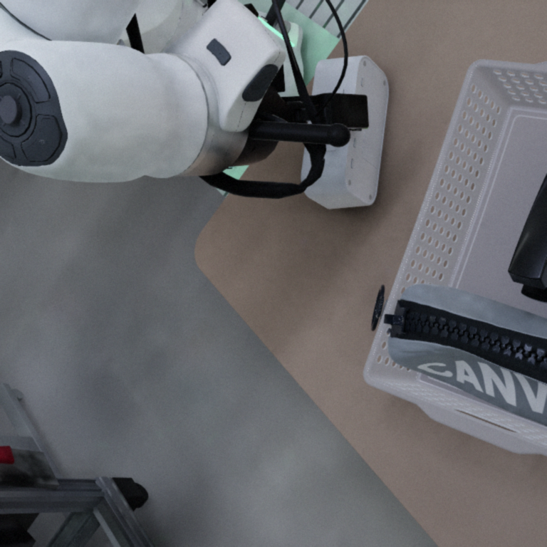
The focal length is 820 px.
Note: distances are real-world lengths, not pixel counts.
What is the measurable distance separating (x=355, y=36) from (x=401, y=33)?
2.16 inches

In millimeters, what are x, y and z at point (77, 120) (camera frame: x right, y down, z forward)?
(-115, -90, 482)

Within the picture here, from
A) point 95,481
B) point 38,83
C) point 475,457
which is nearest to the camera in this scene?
point 38,83

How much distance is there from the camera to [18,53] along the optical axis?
480 millimetres

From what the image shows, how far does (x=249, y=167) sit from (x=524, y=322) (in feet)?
1.20

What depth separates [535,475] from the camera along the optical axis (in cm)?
65.5

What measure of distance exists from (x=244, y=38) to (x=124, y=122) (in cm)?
11.9

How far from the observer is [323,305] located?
807 millimetres

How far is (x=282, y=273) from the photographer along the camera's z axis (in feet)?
2.77

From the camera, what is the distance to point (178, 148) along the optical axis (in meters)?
0.56

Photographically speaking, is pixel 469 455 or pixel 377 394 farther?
pixel 377 394

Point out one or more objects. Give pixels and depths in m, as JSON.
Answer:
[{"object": "basket", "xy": [501, 201], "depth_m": 0.719}, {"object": "grey pencil case", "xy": [512, 357], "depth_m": 0.589}]

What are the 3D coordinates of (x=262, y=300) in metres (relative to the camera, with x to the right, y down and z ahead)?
(-0.011, 0.028, 0.853)

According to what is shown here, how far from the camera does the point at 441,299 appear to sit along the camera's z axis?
0.66 metres

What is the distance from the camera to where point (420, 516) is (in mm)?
703

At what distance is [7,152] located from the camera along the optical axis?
50.0cm

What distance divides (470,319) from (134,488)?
1.56 metres

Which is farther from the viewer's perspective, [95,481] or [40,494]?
[95,481]
